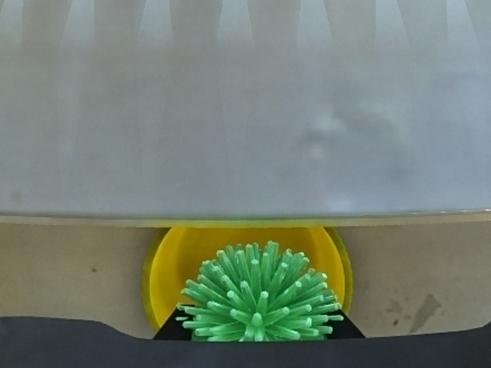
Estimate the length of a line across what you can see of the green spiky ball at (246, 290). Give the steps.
Real size: about 3.5 cm
Endpoints: (181, 290), (332, 290)
Size in the image = 332 - 181 = 151 px
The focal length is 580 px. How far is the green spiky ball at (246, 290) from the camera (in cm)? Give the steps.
Depth = focal length * real size / size in the image = 580 * 3.5 / 151 = 13.4 cm
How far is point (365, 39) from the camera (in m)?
0.145
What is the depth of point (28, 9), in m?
0.148
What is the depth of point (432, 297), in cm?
19.3
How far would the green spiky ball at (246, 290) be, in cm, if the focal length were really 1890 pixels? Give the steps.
Depth = focal length * real size / size in the image = 1890 * 3.5 / 151 = 43.8 cm
